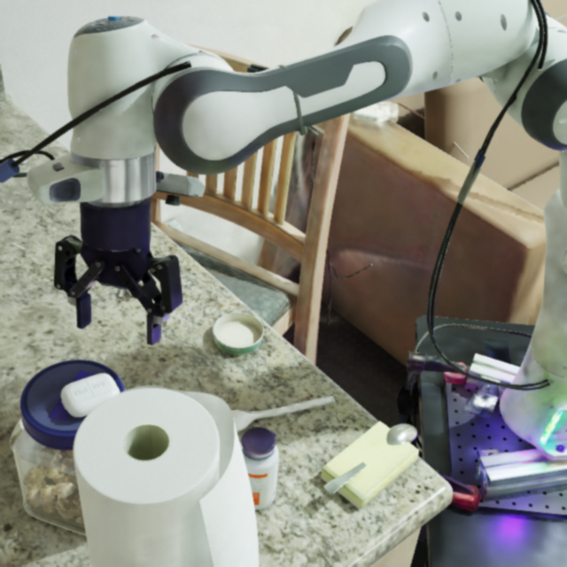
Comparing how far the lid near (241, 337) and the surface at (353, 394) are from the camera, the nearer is the lid near (241, 337).
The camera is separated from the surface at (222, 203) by 2.0 m.
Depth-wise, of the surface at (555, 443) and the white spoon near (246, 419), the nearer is the white spoon near (246, 419).
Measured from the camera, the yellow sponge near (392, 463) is 1.2 m away.
